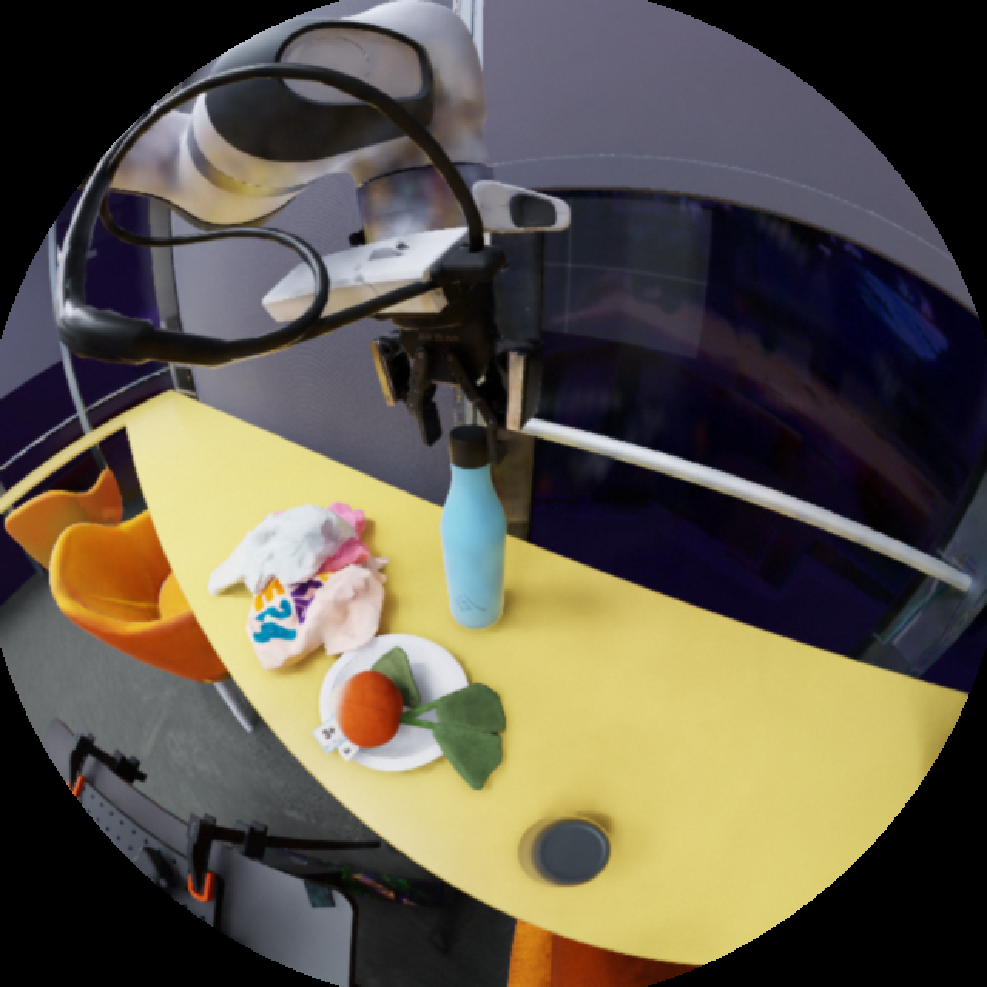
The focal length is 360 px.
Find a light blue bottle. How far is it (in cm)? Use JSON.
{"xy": [463, 532], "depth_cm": 33.7}
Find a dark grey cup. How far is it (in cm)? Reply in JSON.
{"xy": [569, 847], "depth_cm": 17.2}
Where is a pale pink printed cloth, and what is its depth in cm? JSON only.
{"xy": [276, 616], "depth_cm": 40.2}
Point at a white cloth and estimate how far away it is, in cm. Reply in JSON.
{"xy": [275, 540], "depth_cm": 43.2}
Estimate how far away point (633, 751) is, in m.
0.29
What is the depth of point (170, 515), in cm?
61.1
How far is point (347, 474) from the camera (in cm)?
75.3
